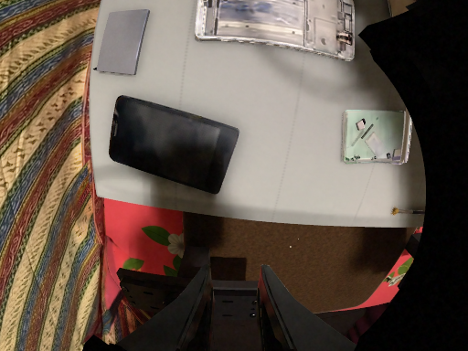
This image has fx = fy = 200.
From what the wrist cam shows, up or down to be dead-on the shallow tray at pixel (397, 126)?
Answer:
up
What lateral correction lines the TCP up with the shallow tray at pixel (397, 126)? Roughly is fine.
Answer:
right: 17 cm
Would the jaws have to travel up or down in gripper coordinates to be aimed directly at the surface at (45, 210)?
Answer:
down
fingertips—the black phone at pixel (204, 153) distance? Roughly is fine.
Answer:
10 cm
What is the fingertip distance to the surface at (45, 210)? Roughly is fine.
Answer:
32 cm
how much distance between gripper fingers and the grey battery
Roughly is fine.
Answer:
18 cm
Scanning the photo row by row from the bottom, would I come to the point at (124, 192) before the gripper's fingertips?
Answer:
no
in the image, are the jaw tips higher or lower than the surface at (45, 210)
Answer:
lower
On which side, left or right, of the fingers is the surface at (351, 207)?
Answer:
right
